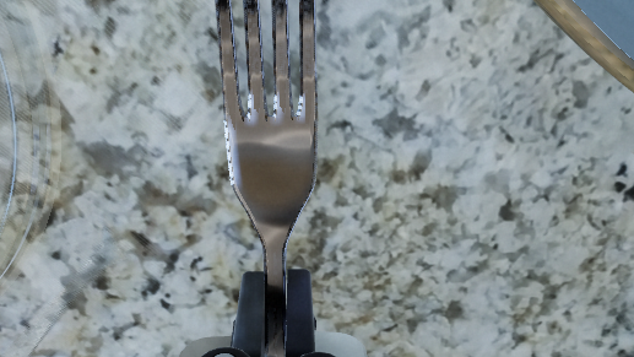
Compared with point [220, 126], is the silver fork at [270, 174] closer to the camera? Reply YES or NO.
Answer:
YES.
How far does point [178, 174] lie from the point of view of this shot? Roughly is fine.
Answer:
Around 19 cm.
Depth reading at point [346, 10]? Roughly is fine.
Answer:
Around 18 cm.
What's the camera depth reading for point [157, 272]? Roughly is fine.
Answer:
Around 21 cm.
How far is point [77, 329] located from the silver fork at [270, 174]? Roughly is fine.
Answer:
Around 13 cm.
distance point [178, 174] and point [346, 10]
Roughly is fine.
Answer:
Around 8 cm.
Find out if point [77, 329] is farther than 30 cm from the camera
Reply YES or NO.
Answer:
NO.
